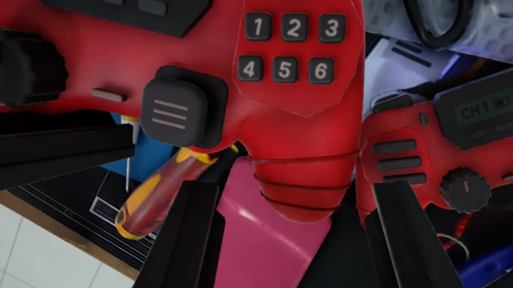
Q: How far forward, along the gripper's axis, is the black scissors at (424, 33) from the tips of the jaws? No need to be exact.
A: About 10 centimetres
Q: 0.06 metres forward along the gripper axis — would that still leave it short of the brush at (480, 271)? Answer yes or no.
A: No
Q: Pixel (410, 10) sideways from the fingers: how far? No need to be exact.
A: 6 centimetres to the right
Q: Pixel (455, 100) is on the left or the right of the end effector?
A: Right
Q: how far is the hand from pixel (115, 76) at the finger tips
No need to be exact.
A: About 7 centimetres
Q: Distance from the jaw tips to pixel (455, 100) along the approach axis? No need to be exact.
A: About 5 centimetres
